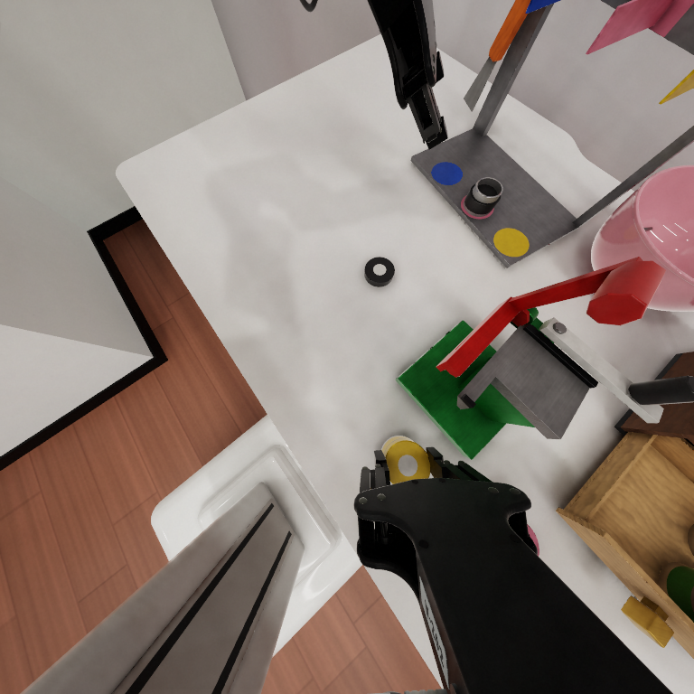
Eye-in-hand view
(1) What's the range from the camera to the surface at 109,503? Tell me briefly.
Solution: 851 mm.
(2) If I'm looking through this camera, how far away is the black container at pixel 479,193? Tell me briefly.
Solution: About 250 mm.
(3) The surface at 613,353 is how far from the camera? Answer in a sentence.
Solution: I'd say 231 mm.
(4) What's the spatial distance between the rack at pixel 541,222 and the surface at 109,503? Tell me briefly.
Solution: Looks like 1604 mm.
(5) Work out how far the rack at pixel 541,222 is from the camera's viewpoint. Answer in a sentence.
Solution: The depth is 267 mm.
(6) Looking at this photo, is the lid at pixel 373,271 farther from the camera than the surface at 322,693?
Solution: No.
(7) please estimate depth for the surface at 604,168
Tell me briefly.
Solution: Maybe 311 mm.
